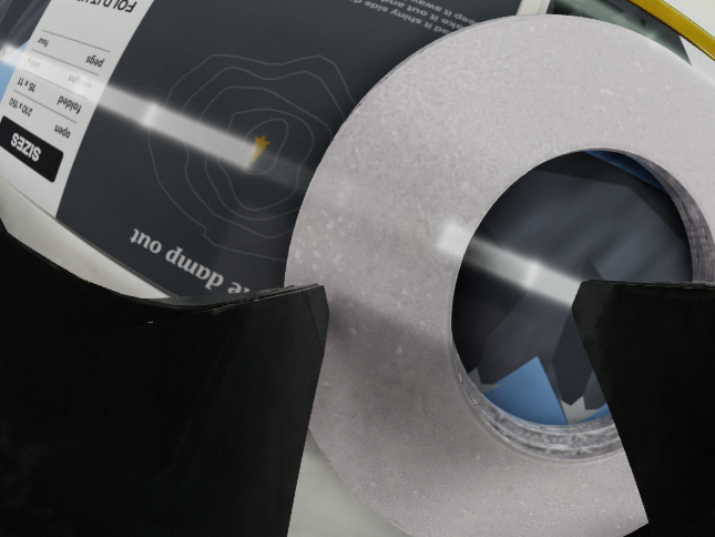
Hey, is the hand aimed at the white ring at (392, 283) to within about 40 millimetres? yes
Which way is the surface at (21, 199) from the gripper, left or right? left
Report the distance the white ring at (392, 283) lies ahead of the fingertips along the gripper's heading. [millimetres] 6
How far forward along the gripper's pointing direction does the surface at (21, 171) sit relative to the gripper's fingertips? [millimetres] 38
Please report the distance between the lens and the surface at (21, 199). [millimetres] 121
